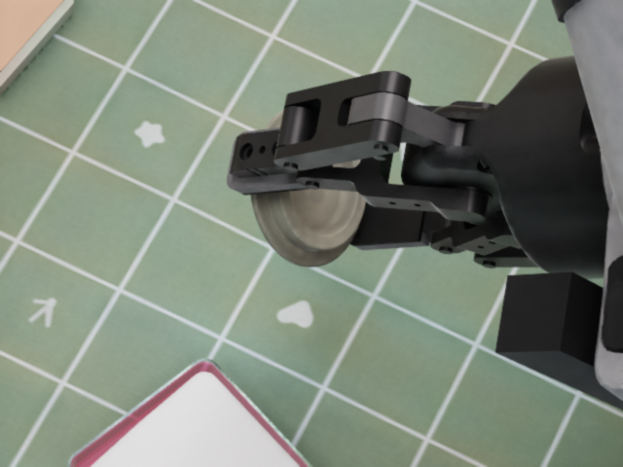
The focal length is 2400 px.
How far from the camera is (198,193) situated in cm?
106.0

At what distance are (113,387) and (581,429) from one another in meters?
0.200

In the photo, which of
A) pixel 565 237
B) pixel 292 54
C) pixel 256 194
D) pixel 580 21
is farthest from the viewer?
pixel 292 54

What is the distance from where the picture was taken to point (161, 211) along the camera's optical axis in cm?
105.4

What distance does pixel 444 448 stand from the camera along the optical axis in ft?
3.323

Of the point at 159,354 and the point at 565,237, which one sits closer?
the point at 565,237

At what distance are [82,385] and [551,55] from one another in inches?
10.78

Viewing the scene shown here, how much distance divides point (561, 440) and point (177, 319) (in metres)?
0.172

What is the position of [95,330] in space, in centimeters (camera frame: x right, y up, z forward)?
(-9.2, -4.1, 102.4)

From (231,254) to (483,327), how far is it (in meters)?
0.114

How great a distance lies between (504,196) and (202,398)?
247mm

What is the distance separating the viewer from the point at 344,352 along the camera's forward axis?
3.378ft

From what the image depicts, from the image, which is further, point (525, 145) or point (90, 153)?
point (90, 153)

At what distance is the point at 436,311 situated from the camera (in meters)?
1.043

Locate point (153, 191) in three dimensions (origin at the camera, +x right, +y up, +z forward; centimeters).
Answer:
(-7.0, 1.9, 105.9)

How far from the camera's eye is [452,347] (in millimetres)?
1036

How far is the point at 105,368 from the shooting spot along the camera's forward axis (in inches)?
40.00

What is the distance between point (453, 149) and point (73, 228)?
302 millimetres

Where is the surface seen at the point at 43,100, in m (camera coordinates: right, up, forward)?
(-0.120, 0.060, 1.076)

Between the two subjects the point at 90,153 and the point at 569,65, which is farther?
the point at 90,153

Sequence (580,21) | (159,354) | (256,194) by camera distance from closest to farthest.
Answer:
(580,21)
(256,194)
(159,354)

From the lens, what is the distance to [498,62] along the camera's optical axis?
1.108 metres

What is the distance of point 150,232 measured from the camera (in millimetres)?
1049
